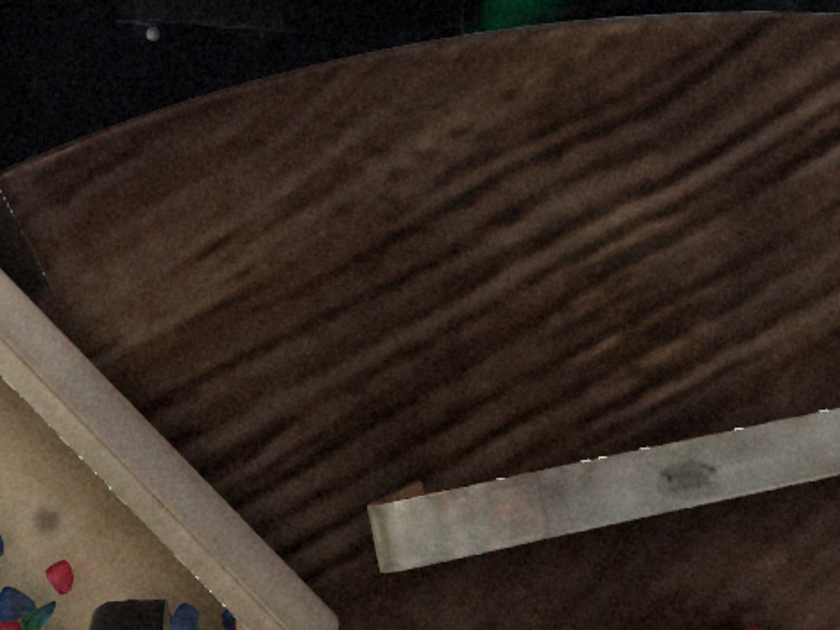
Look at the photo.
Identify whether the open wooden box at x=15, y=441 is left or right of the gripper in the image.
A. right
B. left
B
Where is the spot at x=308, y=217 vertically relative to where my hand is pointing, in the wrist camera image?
0.2 inches up
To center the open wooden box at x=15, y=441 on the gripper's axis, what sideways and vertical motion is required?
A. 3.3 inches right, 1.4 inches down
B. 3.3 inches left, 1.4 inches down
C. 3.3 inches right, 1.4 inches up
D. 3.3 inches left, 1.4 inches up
B
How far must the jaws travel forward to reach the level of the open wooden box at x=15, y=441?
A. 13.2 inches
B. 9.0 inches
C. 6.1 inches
C
